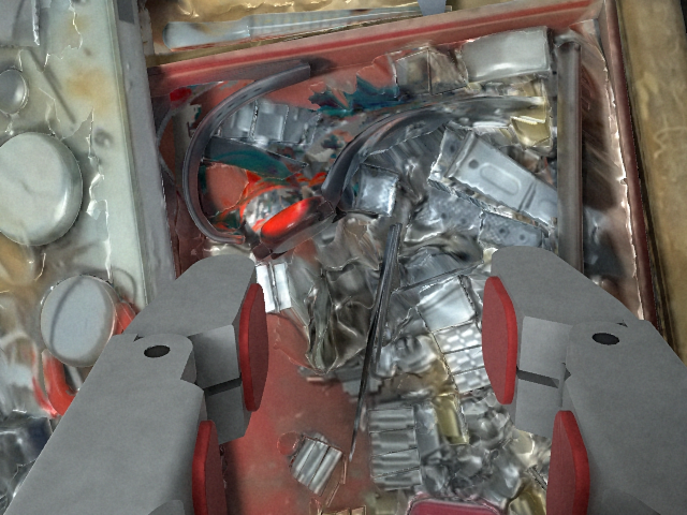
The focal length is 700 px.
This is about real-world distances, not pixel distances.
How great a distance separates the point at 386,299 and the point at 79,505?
191mm

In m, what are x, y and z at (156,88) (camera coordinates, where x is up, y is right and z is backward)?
(0.080, -0.088, -0.331)

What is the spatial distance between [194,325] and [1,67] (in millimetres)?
179

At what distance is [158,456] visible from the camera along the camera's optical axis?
0.413 feet

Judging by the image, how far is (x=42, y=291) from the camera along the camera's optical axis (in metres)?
0.278

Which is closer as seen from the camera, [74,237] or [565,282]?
[565,282]

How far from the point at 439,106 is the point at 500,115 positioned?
26 mm

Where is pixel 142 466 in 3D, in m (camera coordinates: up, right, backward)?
(-0.037, -0.036, -0.124)

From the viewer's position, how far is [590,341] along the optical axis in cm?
15.7

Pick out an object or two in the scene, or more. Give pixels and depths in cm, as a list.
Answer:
- silver metal plate (498,178): 29.2 cm
- whitish-grey disc (38,182): 27.0 cm
- curved band (491,115): 29.8 cm

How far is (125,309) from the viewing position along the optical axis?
0.858ft

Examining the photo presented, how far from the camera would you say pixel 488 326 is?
200 mm

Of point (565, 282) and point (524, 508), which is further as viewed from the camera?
point (524, 508)

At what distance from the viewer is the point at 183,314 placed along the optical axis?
0.586 ft

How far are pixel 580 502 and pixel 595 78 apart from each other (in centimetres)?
20.3

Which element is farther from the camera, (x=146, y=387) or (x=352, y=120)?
(x=352, y=120)

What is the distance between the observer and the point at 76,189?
0.268 m

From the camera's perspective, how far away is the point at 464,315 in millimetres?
300
